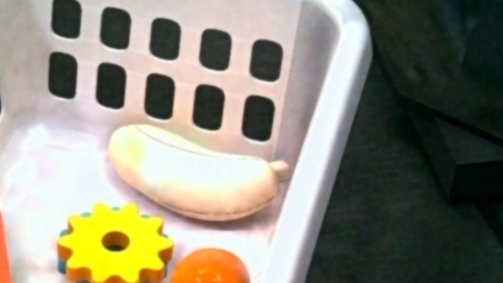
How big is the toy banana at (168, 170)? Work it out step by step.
True size ≈ 8.4 cm
Opposite edges: (109, 154), (273, 198)
Size in pixels = √((273 - 109)² + (198 - 154)²) = 170 px
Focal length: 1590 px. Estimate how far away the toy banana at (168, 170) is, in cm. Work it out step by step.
Distance = focal length · true size / size in pixels = 1590 · 8.4 / 170 = 78.6 cm
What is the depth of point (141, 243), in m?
0.737
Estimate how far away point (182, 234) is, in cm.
77.0
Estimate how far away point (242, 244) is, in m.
0.770
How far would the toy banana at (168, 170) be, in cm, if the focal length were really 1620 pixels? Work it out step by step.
Distance = focal length · true size / size in pixels = 1620 · 8.4 / 170 = 80.0 cm
